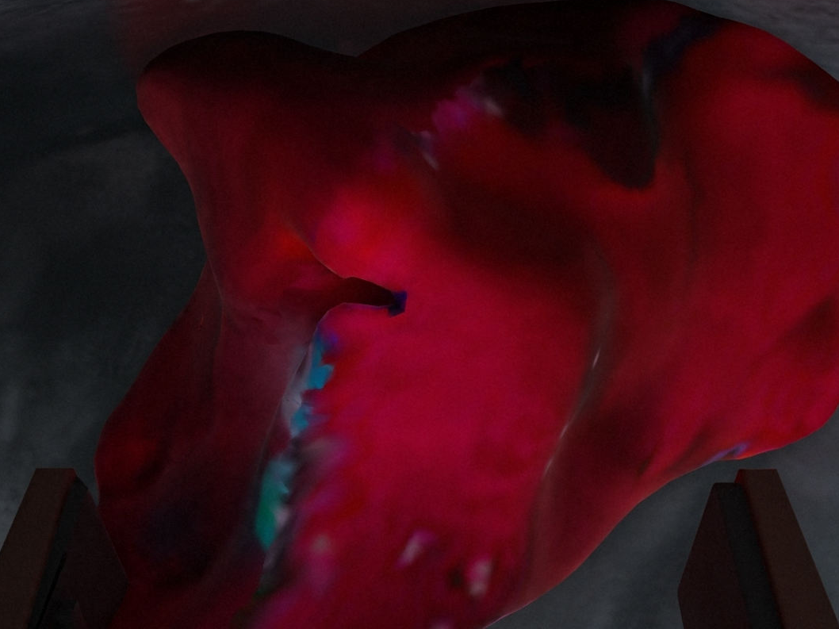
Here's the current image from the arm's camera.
How far would the fingers have to move in a straight line to touch the surface at (151, 190)? Report lengths in millimetres. Use a full sentence. Answer: The Euclidean distance from the gripper fingertips to the surface at (151, 190) is 84 millimeters.
I need to line up with the surface at (763, 148). How far sideways? Report lengths in millimetres. Use a full sentence. Answer: The lateral move that lines the hand up with the surface at (763, 148) is 48 millimeters to the right.
Project the fingertip-to-surface at (763, 148) vector onto the approach axis: how long is it? Report lengths in millimetres. Use a full sentence. Answer: Counting only the direction the gripper points, the surface at (763, 148) is ahead of the jaw tips by 44 millimeters.
